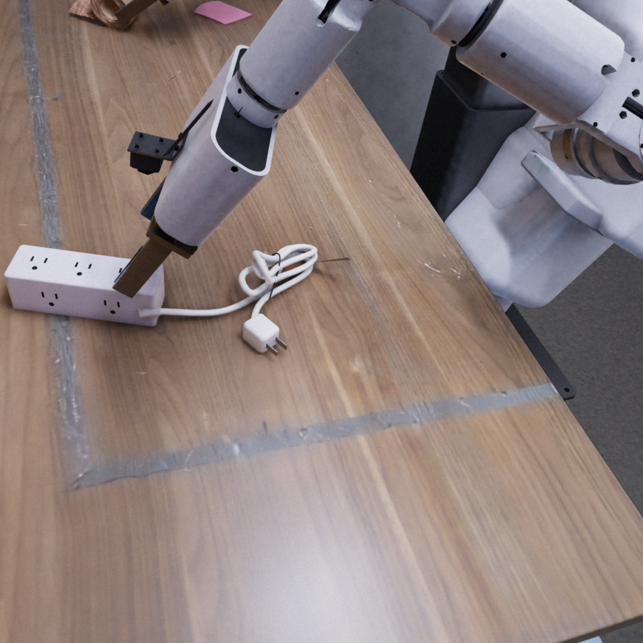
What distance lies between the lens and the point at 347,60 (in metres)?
1.74

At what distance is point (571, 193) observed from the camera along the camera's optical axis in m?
0.95

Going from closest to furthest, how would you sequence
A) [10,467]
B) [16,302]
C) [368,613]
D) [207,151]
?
[207,151]
[368,613]
[10,467]
[16,302]

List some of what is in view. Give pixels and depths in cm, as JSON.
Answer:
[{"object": "pink sticky note", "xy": [222, 10], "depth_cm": 118.9}, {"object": "white power strip", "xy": [95, 277], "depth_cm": 63.8}]

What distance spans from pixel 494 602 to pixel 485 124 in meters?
0.80

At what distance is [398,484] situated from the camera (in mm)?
582

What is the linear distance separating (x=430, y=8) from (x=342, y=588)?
43.2cm

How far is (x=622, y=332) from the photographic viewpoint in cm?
204.4

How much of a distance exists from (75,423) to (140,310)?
12.4 cm

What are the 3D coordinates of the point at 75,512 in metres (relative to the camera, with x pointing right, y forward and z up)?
(-0.193, 0.526, -0.150)

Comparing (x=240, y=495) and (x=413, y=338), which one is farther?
(x=413, y=338)

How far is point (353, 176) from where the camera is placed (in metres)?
0.90

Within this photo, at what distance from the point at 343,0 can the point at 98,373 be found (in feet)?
1.27

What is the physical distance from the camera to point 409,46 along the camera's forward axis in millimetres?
1764

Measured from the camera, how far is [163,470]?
1.842 ft

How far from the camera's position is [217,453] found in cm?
57.9

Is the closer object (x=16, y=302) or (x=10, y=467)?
(x=10, y=467)

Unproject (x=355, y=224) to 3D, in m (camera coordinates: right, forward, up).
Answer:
(0.042, 0.824, 0.121)
